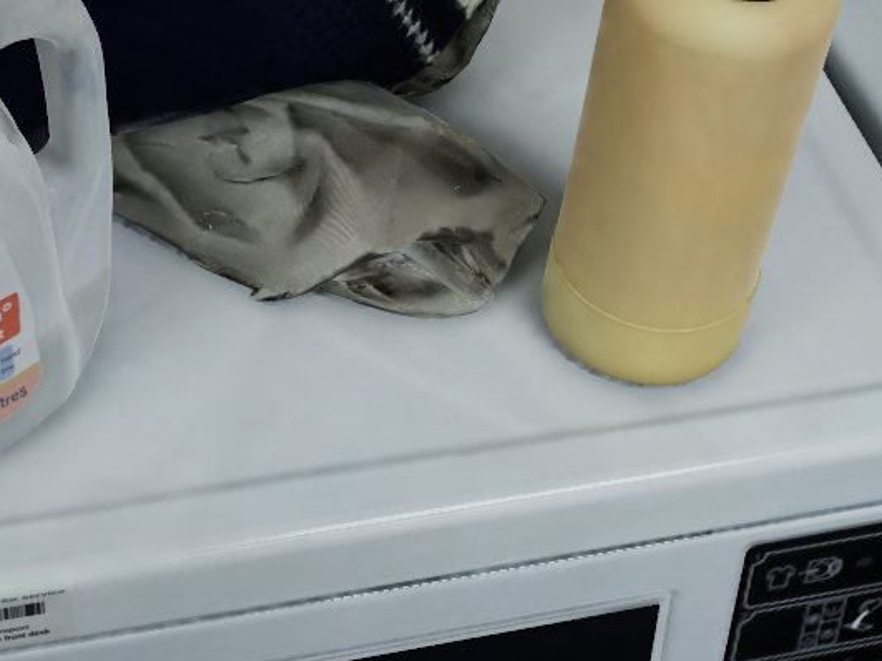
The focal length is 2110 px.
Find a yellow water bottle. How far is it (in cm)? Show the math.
Position in the image: (726, 141)
Opposite edges: (573, 155), (780, 201)
Size in the image = √((780 − 573)² + (201 − 155)²) = 212 px
True size ≈ 8.8 cm
Depth = focal length × true size / size in the image = 2110 × 8.8 / 212 = 87.6 cm
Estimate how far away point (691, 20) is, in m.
0.785
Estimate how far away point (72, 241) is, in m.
0.855
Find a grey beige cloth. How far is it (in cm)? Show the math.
Position in the image: (318, 213)
Opposite edges: (299, 86), (381, 310)
Size in the image = √((381 − 299)² + (310 − 86)²) = 239 px
True size ≈ 10.9 cm
Depth = focal length × true size / size in the image = 2110 × 10.9 / 239 = 96.2 cm
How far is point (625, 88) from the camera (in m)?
0.822
